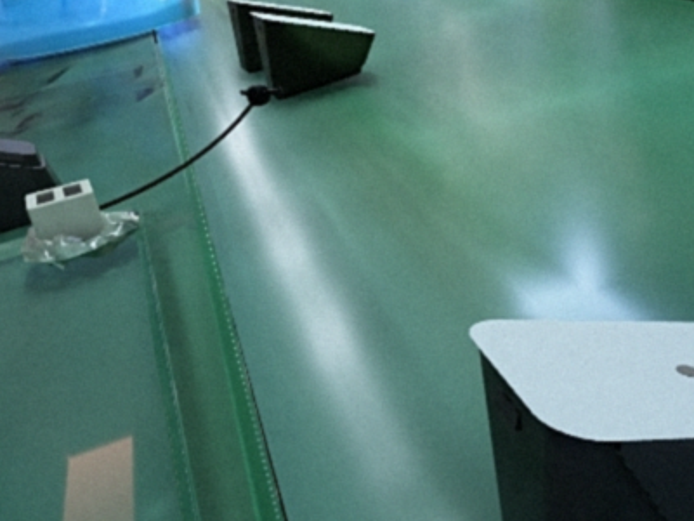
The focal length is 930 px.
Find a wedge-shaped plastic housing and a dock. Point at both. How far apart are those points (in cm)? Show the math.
Wedge-shaped plastic housing: pixel (658, 474), depth ≈ 13.4 cm
Dock: pixel (332, 59), depth ≈ 54.1 cm
Difference in the image plane ≈ 19.8 cm
Depth difference = 54.1 - 13.4 = 40.7 cm
Distance = √(difference in the image plane² + depth difference²) = √(19.8² + 40.7²) = 45.3 cm
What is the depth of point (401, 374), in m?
0.243
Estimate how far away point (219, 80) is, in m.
0.627
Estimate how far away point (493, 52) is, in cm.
57.6
